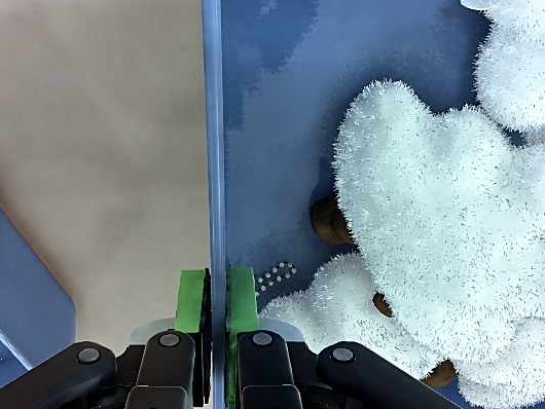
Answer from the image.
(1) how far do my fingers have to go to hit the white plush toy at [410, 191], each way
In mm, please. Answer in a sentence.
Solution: Head 61 mm right, 28 mm up and 17 mm forward.
